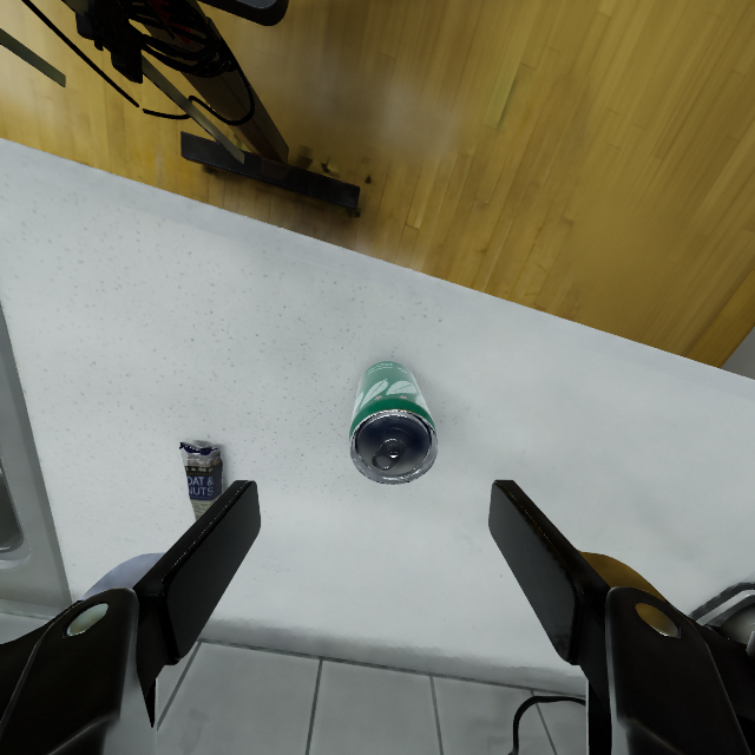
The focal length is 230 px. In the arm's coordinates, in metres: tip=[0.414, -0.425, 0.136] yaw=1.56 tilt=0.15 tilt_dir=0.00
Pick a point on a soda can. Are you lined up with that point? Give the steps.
Soda can: at (409, 437)
Where the gripper would land: (375, 427)
Offset right in the picture ~ 0.020 m
Offset up in the picture ~ -0.007 m
Picture right, in the arm's axes = (cos(yaw), sin(yaw)) = (cos(1.56), sin(1.56)) = (0.011, 1.000)
Picture up, in the arm's axes = (-sin(yaw), cos(yaw)) = (-1.000, 0.011)
Move = offset right * picture right + offset up * picture up = 0.020 * (0.011, 1.000) + (-0.007) * (-1.000, 0.011) = (0.007, 0.020) m
New position = tip + move = (0.414, -0.425) + (0.007, 0.020) = (0.421, -0.405) m
Distance to move = sqrt(0.007**2 + 0.020**2) = 0.021 m
Lined up (within 0.02 m)? 0.021 >= 0.02, so no
